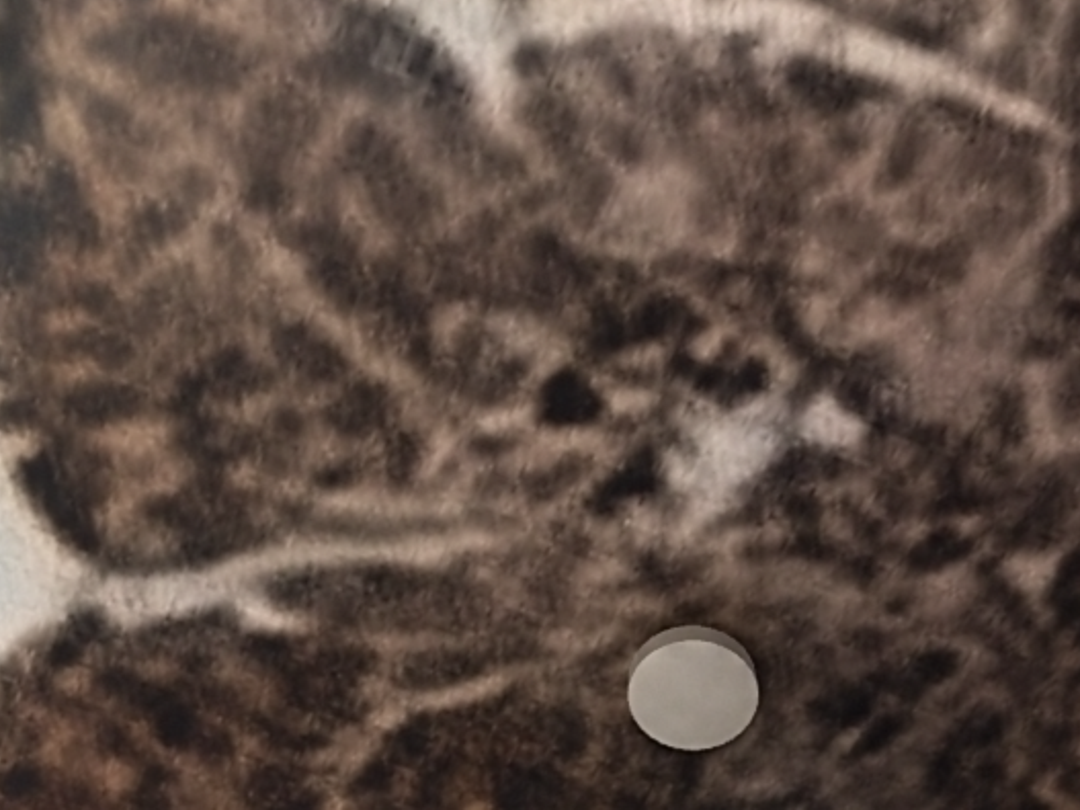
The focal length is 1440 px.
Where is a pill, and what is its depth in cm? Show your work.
Pixel: (675, 690)
Endpoints: (629, 687), (757, 687)
Apparent span = 757 - 629 = 128 px
True span ~ 1.2 cm
Distance from the camera = focal length * true span / apparent span = 1440 * 1.2 / 128 = 13.5 cm
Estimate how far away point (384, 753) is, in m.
0.14
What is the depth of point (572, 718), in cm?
13.9
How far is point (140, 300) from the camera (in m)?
0.12
